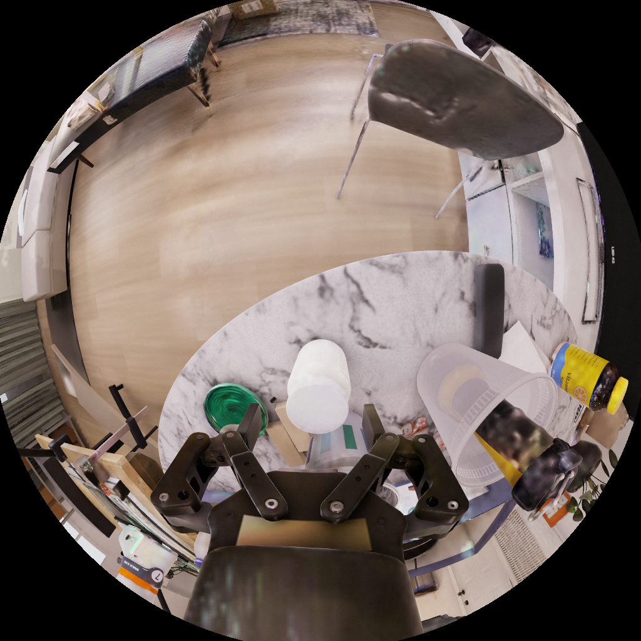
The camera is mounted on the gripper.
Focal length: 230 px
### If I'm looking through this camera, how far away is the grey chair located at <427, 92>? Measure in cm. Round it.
23

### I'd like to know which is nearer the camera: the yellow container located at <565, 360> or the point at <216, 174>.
yellow container located at <565, 360>

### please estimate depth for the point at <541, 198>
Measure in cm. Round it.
44

